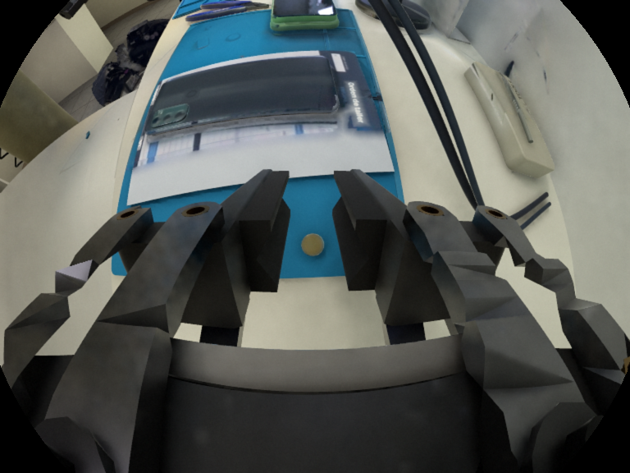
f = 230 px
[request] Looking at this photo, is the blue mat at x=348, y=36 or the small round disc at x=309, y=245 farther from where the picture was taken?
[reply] the blue mat
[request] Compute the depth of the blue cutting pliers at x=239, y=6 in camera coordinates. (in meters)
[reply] approx. 0.206 m
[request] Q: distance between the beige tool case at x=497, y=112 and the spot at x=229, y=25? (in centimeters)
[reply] approx. 33.6 cm
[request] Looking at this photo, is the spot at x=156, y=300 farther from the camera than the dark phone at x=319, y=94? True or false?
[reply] false
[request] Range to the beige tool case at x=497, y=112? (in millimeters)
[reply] approx. 166 mm
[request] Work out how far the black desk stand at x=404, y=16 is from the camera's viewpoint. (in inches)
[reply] approx. 2.7 in
